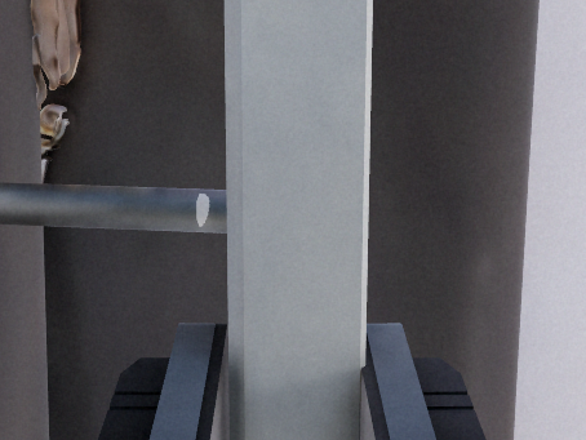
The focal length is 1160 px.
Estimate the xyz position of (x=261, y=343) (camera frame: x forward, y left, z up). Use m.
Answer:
(0.142, 0.004, -0.015)

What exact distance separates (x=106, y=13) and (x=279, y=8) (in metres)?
1.10

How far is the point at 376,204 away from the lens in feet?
4.13

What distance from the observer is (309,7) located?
0.13 metres

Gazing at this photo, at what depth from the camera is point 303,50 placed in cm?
13.3

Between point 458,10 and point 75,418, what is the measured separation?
2.052 ft

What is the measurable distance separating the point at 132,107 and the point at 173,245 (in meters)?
0.16

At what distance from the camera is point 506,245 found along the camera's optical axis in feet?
4.35

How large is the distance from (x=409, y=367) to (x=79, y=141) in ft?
3.72

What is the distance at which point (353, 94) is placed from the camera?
13.4cm

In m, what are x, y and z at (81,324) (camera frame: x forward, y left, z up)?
(1.295, 0.237, -0.117)

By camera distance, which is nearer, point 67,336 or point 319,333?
point 319,333

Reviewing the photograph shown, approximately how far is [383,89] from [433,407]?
1.10m

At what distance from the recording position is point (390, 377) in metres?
0.14

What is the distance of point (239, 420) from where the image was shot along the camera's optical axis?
0.14 metres

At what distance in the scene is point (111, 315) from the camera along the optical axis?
4.213 feet

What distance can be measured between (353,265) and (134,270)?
1145mm

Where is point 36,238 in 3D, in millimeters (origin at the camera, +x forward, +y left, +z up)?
(1178, 262, -18)

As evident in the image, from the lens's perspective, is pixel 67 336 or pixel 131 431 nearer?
pixel 131 431

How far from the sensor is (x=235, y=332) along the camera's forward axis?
143mm
